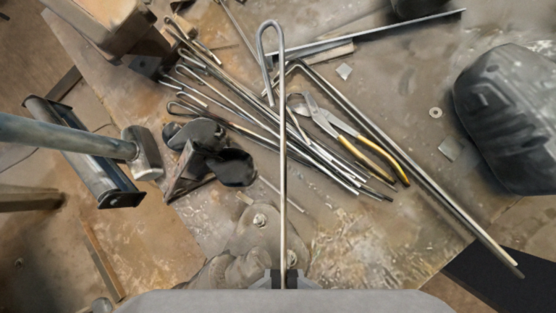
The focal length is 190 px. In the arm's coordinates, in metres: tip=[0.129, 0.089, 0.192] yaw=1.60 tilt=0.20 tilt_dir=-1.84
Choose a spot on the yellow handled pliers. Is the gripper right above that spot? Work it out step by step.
Yellow handled pliers: at (310, 111)
Where the gripper would land: (296, 239)
Error right in the image ≈ 0.028 m
Error up in the image ≈ 0.213 m
Image right, in the arm's axes = (cos(yaw), sin(yaw)) = (cos(1.60), sin(1.60)) = (-0.029, 1.000)
Image up, in the arm's axes = (-sin(yaw), cos(yaw)) = (-1.000, -0.029)
Move = error right × image right + error up × image up = 0.028 × (-0.029, 1.000) + 0.213 × (-1.000, -0.029) = (-0.214, 0.022) m
Goal = tip + move = (0.129, 0.089) + (-0.214, 0.022) = (-0.085, 0.111) m
Distance to move = √((-0.214)² + 0.022²) = 0.215 m
Lined up (within 0.02 m)? 0.215 ≥ 0.02, so no
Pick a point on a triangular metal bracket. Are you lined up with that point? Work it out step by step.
Triangular metal bracket: at (175, 183)
Where the gripper would land: (296, 239)
Error right in the image ≈ -0.201 m
Error up in the image ≈ 0.089 m
Image right, in the arm's axes = (cos(yaw), sin(yaw)) = (cos(1.60), sin(1.60)) = (-0.029, 1.000)
Image up, in the arm's axes = (-sin(yaw), cos(yaw)) = (-1.000, -0.029)
Move = error right × image right + error up × image up = -0.201 × (-0.029, 1.000) + 0.089 × (-1.000, -0.029) = (-0.083, -0.204) m
Goal = tip + move = (0.129, 0.089) + (-0.083, -0.204) = (0.046, -0.115) m
Distance to move = √((-0.083)² + (-0.204)²) = 0.220 m
Lined up (within 0.02 m)? 0.220 ≥ 0.02, so no
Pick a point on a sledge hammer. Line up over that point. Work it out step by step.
Sledge hammer: at (132, 151)
Where the gripper would land: (296, 239)
Error right in the image ≈ -0.284 m
Error up in the image ≈ 0.146 m
Image right, in the arm's axes = (cos(yaw), sin(yaw)) = (cos(1.60), sin(1.60)) = (-0.029, 1.000)
Image up, in the arm's axes = (-sin(yaw), cos(yaw)) = (-1.000, -0.029)
Move = error right × image right + error up × image up = -0.284 × (-0.029, 1.000) + 0.146 × (-1.000, -0.029) = (-0.138, -0.288) m
Goal = tip + move = (0.129, 0.089) + (-0.138, -0.288) = (-0.009, -0.199) m
Distance to move = √((-0.138)² + (-0.288)²) = 0.319 m
Already lined up (within 0.02 m)? 0.319 ≥ 0.02, so no
